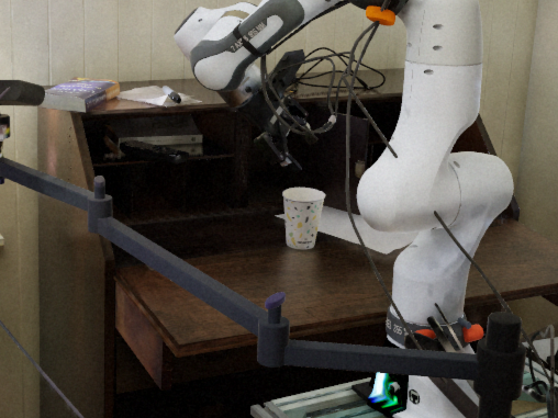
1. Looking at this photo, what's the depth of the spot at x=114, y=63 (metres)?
2.5
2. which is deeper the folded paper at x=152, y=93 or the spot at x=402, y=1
folded paper at x=152, y=93
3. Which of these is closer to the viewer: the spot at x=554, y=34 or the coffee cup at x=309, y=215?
coffee cup at x=309, y=215
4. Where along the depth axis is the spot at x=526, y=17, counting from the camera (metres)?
3.0
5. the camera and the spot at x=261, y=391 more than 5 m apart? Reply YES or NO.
NO
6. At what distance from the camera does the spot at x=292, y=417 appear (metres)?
1.6
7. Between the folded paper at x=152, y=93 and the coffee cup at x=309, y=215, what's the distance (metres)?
0.5
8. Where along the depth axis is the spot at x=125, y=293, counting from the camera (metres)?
2.0
